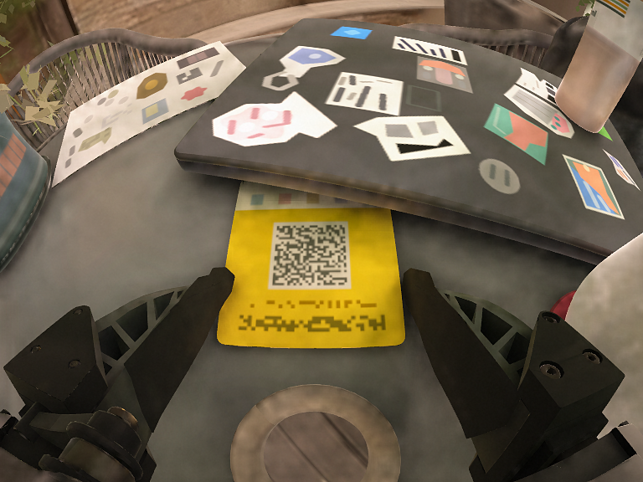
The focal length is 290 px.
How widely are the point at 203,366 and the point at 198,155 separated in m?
0.105

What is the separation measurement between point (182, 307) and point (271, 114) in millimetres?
118

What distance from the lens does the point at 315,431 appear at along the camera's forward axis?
2.198 ft

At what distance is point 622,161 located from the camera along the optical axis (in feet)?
0.459

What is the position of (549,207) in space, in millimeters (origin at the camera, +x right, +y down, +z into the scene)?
(119, -17, 116)

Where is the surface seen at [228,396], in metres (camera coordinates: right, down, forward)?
(-0.038, 0.064, 0.102)

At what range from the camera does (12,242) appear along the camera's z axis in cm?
13.1

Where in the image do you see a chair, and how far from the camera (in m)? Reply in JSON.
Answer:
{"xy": [117, 33], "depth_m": 0.414}

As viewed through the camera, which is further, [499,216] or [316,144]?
[316,144]

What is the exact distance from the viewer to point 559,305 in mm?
112

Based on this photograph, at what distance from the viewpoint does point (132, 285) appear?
127 millimetres

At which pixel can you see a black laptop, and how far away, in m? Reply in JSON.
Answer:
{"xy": [398, 114], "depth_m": 0.150}

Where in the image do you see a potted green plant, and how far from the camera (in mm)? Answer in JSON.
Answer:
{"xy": [33, 187], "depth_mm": 149}

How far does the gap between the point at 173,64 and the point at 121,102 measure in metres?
0.077

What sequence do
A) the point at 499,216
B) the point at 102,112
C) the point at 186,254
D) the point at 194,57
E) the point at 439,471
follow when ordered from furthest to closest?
the point at 194,57
the point at 102,112
the point at 186,254
the point at 499,216
the point at 439,471

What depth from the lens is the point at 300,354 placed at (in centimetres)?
11.2

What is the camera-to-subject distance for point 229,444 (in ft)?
0.300

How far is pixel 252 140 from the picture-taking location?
14.2 centimetres

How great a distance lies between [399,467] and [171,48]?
0.616m

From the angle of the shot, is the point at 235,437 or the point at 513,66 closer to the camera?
the point at 235,437

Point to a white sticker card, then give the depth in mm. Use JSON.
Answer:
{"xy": [172, 92], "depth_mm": 223}
